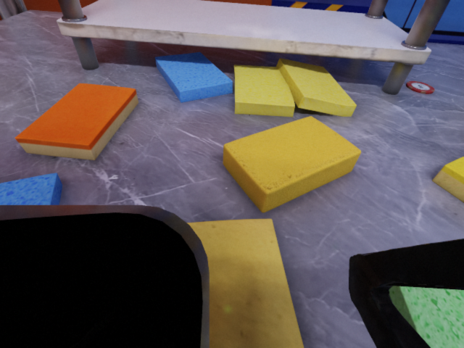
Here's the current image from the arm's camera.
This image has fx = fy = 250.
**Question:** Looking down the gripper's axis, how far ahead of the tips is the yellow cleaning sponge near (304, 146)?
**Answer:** It's 13.7 centimetres.

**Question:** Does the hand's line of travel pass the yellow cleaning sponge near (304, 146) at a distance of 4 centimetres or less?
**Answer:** No.

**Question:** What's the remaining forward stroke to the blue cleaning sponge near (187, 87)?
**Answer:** 22.9 centimetres or so.

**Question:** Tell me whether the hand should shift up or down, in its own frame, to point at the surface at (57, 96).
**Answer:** The gripper should go up.

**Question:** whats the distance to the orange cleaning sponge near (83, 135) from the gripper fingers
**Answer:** Estimated at 20.9 centimetres.

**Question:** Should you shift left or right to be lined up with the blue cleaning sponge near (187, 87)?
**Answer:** For the blue cleaning sponge near (187, 87), it's left.

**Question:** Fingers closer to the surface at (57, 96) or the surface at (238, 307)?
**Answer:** The surface at (238, 307) is the closer one.

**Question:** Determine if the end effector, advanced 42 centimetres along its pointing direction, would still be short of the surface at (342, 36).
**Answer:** No.

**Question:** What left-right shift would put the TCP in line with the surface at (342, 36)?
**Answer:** Around 15.8 centimetres to the right.

